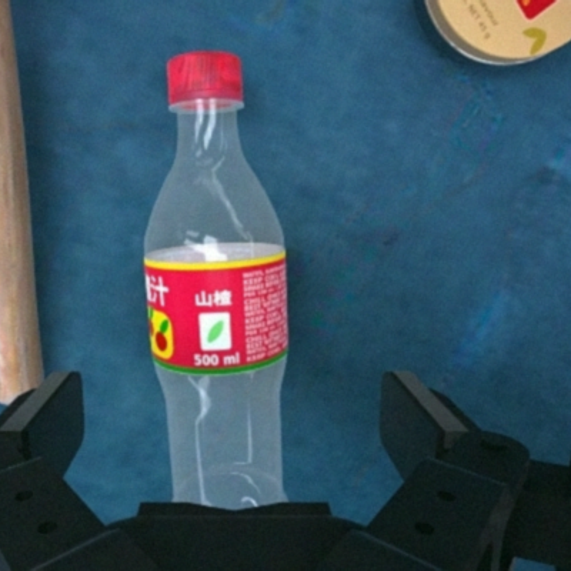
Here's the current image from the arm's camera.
Along the tool's pointing axis, how far past the tip is the surface at <507, 3> (centimetres)? Answer: 8.7 centimetres.
Along the tool's pointing axis, how far past the tip is the round tin seen at <438, 43> (centimetres)? Answer: 10.6 centimetres.
Along the tool's pointing axis, how far past the tip is the clear plastic bottle seen at <200, 283> (centimetres)? Answer: 5.1 centimetres.
